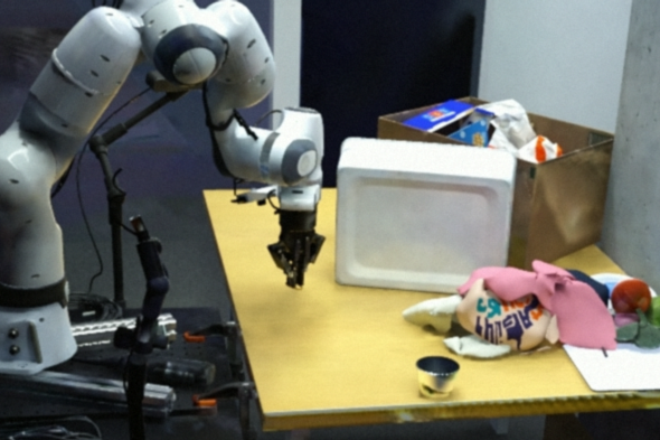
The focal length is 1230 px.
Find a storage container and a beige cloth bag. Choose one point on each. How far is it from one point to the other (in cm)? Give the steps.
Storage container: pixel (418, 245), depth ~ 261.3 cm
Beige cloth bag: pixel (533, 320), depth ~ 236.5 cm
Difference across the image ~ 27.0 cm
Depth difference = 261.3 - 236.5 = 24.8 cm
Straight-line distance = sqrt(difference across the image**2 + depth difference**2) = sqrt(27.0**2 + 24.8**2) = 36.7 cm
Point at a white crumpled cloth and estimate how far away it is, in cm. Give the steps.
Location: (439, 318)
Edge pixels: (433, 299), (439, 331)
Span in the image = sqrt((439 - 433)**2 + (331 - 299)**2) = 33 px
Actual span ~ 6.6 cm
Depth = focal length * actual span / span in the image = 1230 * 6.6 / 33 = 246.0 cm
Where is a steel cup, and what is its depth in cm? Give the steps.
Location: (432, 368)
Edge pixels: (417, 376), (456, 376)
Span in the image = 456 - 417 = 39 px
Actual span ~ 7.0 cm
Depth = focal length * actual span / span in the image = 1230 * 7.0 / 39 = 220.8 cm
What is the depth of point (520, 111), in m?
3.056
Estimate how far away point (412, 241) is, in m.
2.610
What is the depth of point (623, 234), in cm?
284.4
